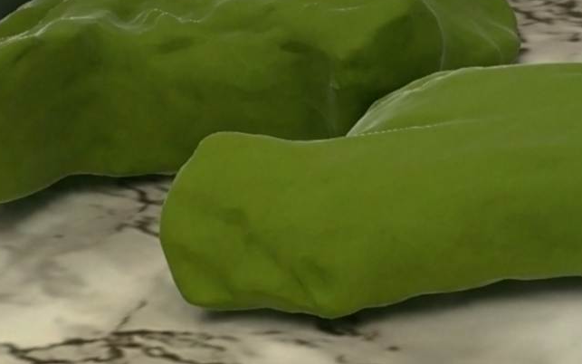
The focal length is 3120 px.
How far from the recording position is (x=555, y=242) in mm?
343

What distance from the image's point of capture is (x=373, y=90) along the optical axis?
384mm

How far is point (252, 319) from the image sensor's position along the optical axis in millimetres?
361

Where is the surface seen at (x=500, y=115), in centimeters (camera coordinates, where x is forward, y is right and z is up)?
(35.8, 2.4, 0.8)

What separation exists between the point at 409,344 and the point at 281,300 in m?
0.017

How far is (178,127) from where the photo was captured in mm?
395

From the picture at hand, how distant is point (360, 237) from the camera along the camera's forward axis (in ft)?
1.144

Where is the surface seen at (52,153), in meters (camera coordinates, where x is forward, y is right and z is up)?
(0.396, -0.030, 0.004)

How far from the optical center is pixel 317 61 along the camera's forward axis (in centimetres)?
38.6

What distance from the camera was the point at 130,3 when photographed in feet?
1.336

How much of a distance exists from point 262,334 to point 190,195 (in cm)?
1.8

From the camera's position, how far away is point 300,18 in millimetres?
388

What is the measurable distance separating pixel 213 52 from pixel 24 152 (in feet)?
0.087

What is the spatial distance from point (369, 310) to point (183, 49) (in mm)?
54
